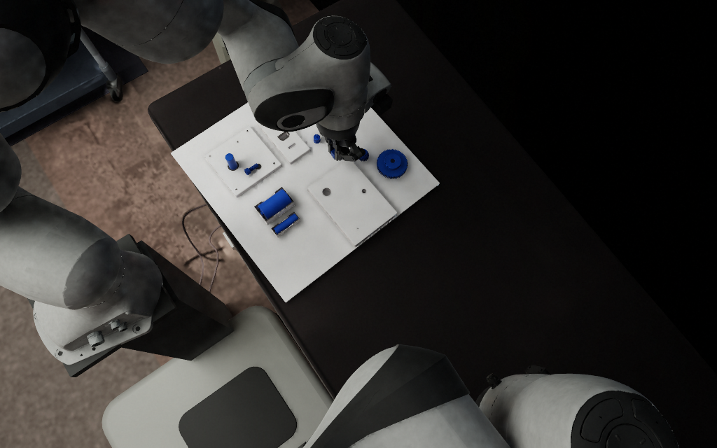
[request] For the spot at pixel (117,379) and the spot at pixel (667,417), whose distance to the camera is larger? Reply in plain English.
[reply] I'd go with the spot at pixel (117,379).
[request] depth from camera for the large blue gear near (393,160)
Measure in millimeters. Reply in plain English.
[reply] It's about 1032 mm away.
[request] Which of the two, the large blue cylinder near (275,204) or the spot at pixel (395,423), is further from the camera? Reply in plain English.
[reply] My answer is the large blue cylinder near (275,204).
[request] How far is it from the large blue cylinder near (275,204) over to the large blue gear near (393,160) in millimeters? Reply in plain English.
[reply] It's about 250 mm.
